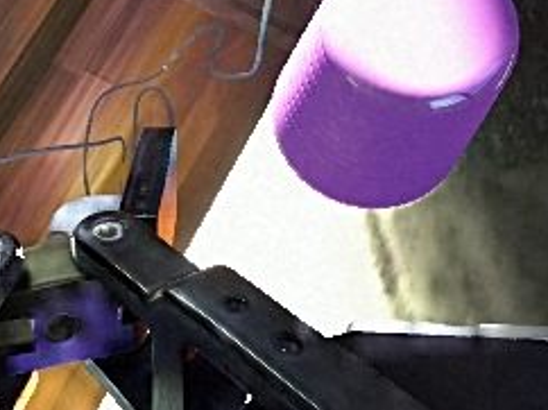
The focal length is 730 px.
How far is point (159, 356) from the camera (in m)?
0.099
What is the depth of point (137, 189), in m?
0.130
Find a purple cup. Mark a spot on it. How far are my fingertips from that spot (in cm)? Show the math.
Where the fingertips would meet: at (364, 157), depth ≈ 17.1 cm
Purple cup: at (352, 98), depth ≈ 21.6 cm
Ahead = object depth - fingertip depth = 21.6 - 17.1 = 4.5 cm
Right of the fingertips ≈ 0.7 cm
Down from the fingertips ≈ -1.7 cm
Total distance = sqrt(ahead^2 + right^2 + down^2) = sqrt(4.5^2 + 0.7^2 + (-1.7)^2) = 4.9 cm
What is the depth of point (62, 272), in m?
0.113
